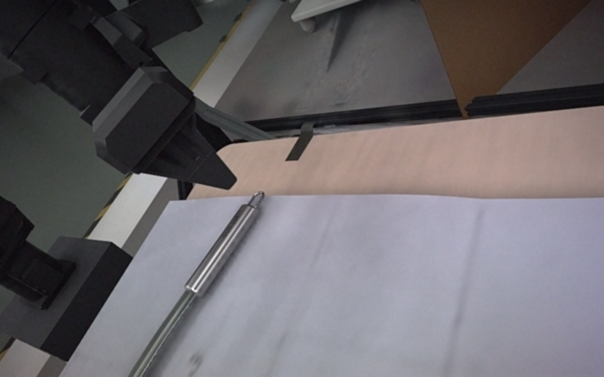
| closer to camera (the spot at (595, 177) vs the spatula at (210, 268)) | The spot at (595, 177) |
| point-to-point distance the spot at (392, 143)–the spatula at (210, 268) | 21 centimeters |
| closer to camera (the spot at (258, 87) vs the spot at (56, 373)) | The spot at (56, 373) |
